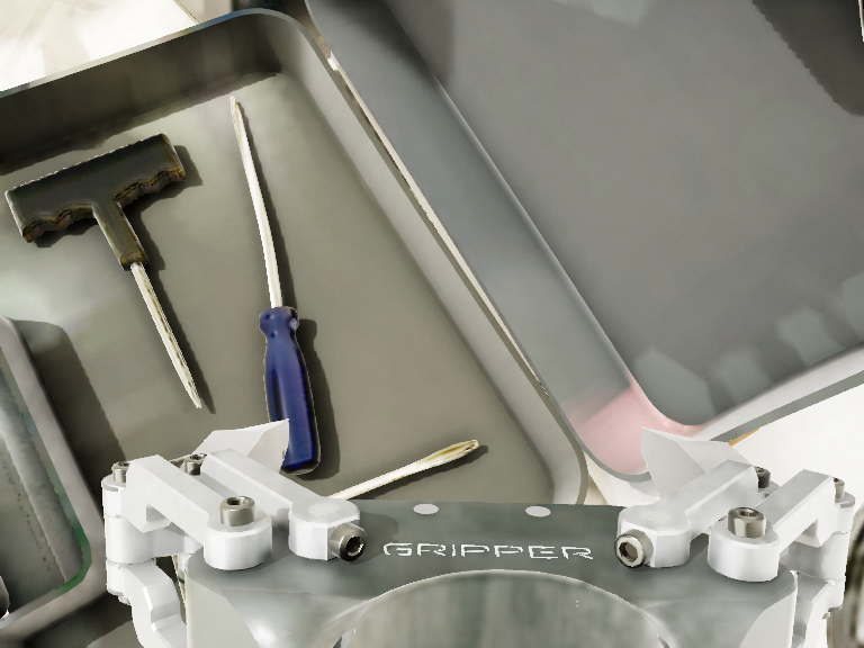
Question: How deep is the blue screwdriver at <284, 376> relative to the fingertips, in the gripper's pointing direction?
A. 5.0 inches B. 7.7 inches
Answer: A. 5.0 inches

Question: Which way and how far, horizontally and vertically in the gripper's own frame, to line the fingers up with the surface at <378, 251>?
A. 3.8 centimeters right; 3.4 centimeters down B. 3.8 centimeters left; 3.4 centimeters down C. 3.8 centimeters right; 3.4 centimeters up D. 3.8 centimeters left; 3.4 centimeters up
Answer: D. 3.8 centimeters left; 3.4 centimeters up

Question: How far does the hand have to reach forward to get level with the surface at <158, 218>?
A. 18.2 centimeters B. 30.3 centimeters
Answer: A. 18.2 centimeters

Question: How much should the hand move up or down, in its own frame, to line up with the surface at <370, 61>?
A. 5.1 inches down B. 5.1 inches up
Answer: B. 5.1 inches up

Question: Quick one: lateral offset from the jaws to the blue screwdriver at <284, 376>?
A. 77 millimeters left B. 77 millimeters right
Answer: A. 77 millimeters left

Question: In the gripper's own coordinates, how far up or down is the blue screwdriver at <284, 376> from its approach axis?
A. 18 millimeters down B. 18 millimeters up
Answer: A. 18 millimeters down

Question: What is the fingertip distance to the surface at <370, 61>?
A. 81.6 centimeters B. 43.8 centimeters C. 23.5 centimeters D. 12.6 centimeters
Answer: C. 23.5 centimeters

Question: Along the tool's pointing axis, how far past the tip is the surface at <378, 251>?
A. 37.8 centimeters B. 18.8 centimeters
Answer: B. 18.8 centimeters

